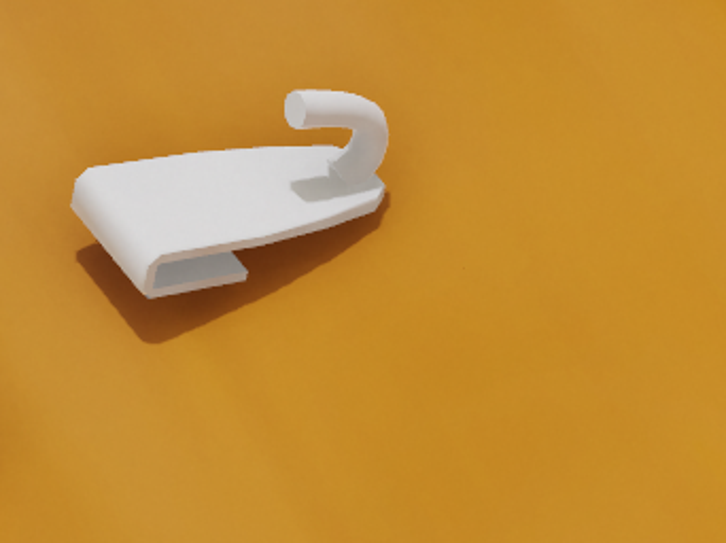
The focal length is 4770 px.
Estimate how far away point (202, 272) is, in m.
0.54
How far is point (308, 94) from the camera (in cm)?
54.5
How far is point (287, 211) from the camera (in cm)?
54.8
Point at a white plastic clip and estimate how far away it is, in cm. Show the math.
Pixel: (198, 194)
Edge pixels: (104, 247), (388, 141)
Apparent span = √((388 − 104)² + (247 − 141)²) = 303 px
Actual span ≈ 3.7 cm
Distance = focal length × actual span ÷ apparent span = 4770 × 3.7 ÷ 303 = 58.2 cm
